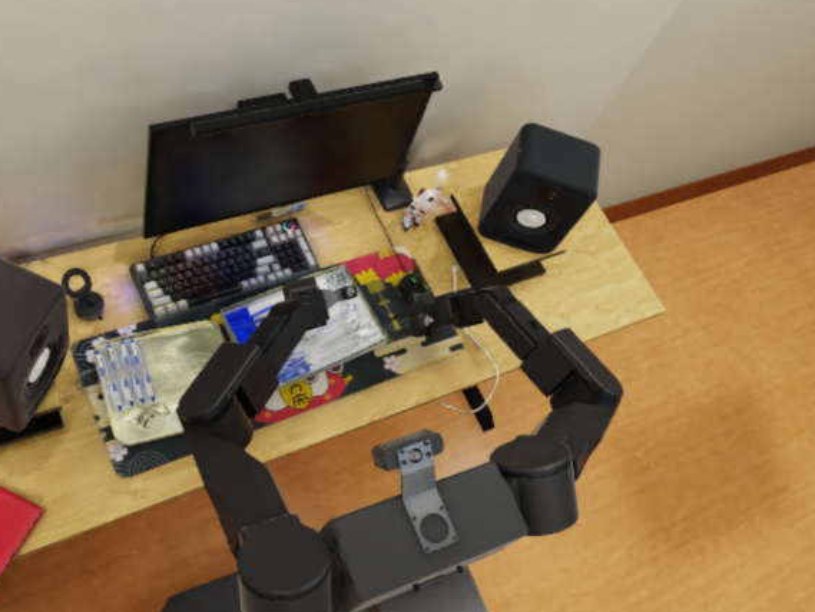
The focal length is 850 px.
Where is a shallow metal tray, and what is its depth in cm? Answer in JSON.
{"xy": [168, 366], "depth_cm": 171.4}
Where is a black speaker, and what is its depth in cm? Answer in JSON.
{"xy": [9, 313], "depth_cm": 129.4}
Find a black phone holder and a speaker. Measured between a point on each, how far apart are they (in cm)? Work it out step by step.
Black phone holder: pixel (86, 307), depth: about 170.9 cm
Speaker: pixel (540, 215), depth: about 183.7 cm
Difference in the image plane: about 95.4 cm
Depth difference = 183.7 - 170.9 = 12.8 cm
Straight-line distance = sqrt(difference in the image plane^2 + depth difference^2) = sqrt(95.4^2 + 12.8^2) = 96.3 cm
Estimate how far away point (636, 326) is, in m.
3.107
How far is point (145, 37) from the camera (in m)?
1.412
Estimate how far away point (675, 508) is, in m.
2.781
